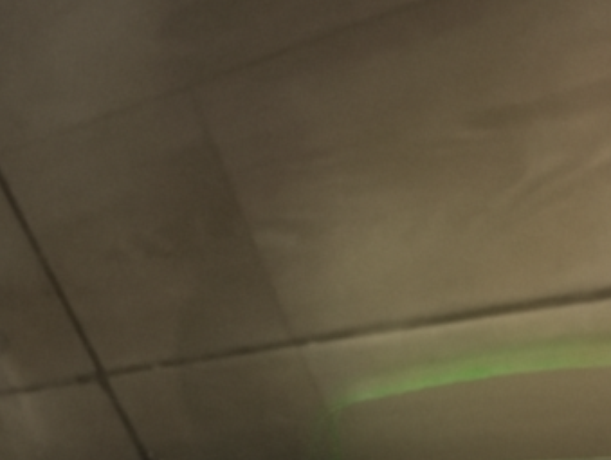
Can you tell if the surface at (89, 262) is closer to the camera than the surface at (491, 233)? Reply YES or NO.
NO.

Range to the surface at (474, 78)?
Looks like 26.6 centimeters.

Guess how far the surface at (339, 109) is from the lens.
The camera is 29.3 centimeters from the surface at (339, 109).

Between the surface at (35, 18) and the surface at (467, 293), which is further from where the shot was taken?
I think the surface at (35, 18).

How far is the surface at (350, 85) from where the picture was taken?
I'd estimate 28.8 centimeters.

